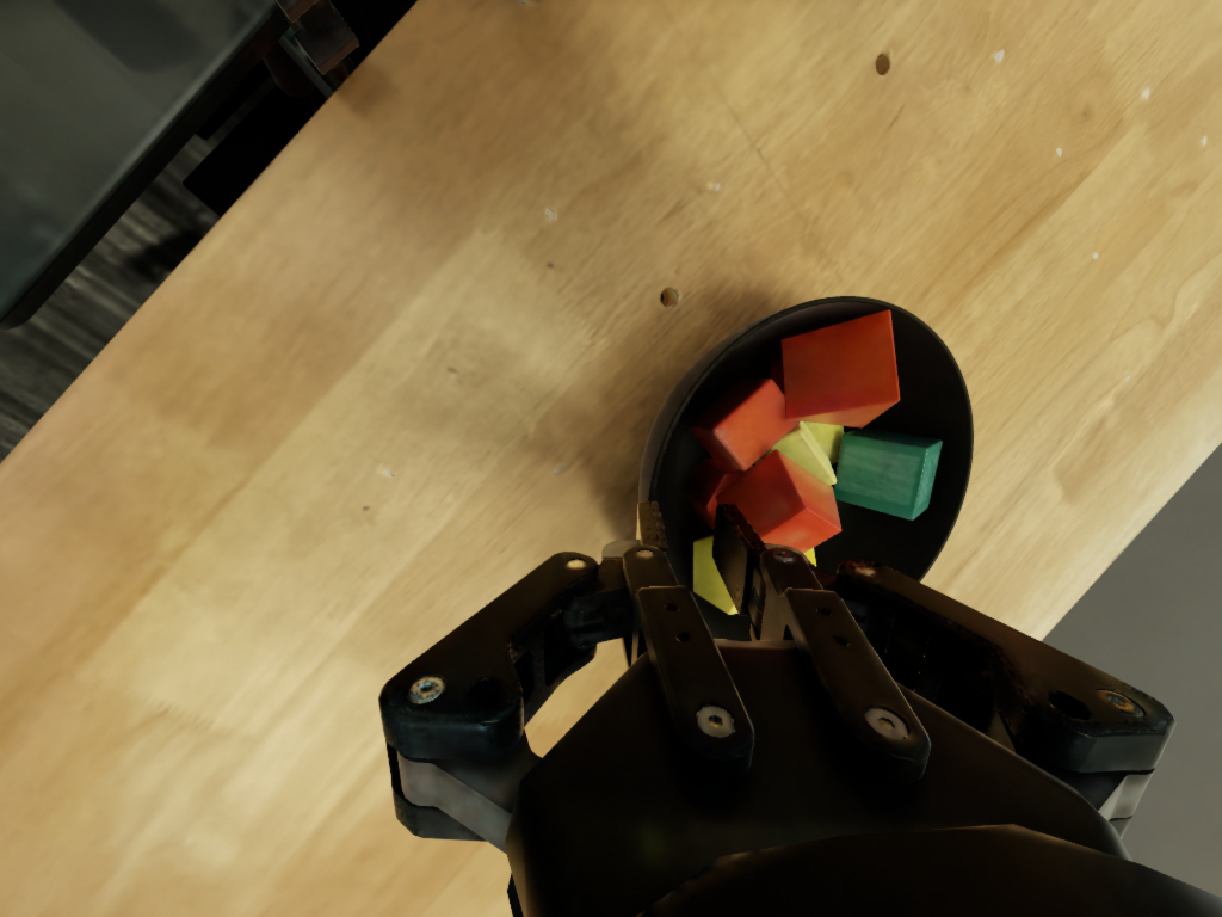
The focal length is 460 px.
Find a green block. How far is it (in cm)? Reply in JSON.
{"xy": [881, 472], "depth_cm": 23.7}
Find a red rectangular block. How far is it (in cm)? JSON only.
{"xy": [748, 418], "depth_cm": 21.7}
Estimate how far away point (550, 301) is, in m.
0.22
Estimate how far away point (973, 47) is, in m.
0.25
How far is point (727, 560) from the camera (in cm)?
15.2
